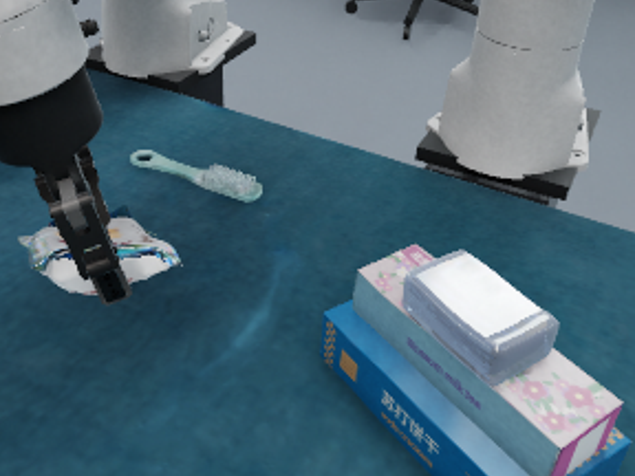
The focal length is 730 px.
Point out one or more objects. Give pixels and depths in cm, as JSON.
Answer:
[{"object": "translucent plastic container", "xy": [492, 347], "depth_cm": 44.3}, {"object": "pink floral box", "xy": [539, 413], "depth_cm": 44.5}, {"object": "light green brush", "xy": [228, 186], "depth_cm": 76.9}]

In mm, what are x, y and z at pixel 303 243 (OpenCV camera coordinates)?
(-15, 6, 712)

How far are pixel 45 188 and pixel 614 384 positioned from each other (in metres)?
0.449

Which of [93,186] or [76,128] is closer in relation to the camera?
[76,128]

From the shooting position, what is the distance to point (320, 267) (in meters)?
0.684

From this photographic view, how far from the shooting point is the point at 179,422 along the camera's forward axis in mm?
534

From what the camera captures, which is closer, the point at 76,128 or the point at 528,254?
the point at 76,128

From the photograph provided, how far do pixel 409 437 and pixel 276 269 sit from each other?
219mm

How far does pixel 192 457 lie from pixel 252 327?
13.5 cm

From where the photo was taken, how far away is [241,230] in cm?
72.4

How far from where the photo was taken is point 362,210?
761 mm

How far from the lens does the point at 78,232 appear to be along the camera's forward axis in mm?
451

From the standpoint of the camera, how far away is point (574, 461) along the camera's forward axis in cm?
45.3

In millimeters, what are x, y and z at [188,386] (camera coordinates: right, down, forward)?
(-99, 114, 561)

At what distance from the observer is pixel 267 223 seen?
73.5 cm

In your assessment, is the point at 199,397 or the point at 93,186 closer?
the point at 93,186

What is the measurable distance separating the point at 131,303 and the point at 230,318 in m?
0.089

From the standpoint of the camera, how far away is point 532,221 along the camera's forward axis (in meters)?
0.759
